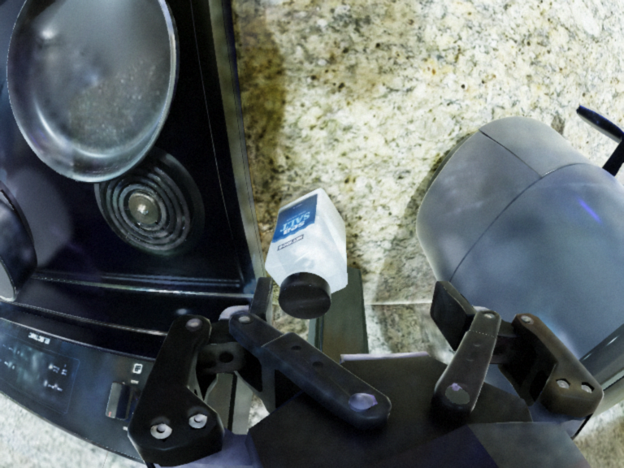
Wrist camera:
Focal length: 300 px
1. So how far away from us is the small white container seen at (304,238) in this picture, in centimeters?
about 33.2 cm
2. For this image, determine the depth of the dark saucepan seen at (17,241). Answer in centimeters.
about 38.4 cm
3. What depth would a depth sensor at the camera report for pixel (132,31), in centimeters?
about 23.6 cm
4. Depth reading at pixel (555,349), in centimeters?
about 8.3 cm
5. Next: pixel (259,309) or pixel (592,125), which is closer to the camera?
pixel (259,309)
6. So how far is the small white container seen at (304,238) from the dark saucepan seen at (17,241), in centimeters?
about 55.4 cm
